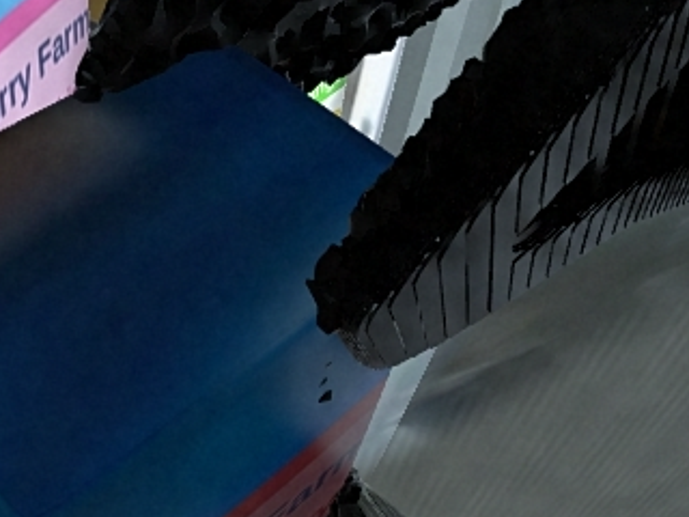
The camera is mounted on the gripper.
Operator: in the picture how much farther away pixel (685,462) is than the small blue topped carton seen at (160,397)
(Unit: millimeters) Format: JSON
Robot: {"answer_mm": 781}
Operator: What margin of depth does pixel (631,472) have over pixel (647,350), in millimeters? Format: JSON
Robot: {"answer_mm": 168}
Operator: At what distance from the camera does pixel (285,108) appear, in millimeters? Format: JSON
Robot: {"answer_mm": 65}
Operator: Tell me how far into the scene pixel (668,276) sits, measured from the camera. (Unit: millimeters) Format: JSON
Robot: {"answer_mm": 600}
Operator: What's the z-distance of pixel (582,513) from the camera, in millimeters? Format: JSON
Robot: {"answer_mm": 912}
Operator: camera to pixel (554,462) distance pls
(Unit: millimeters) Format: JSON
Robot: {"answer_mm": 812}
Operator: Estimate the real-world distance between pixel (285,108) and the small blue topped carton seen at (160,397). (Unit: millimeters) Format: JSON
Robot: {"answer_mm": 28}
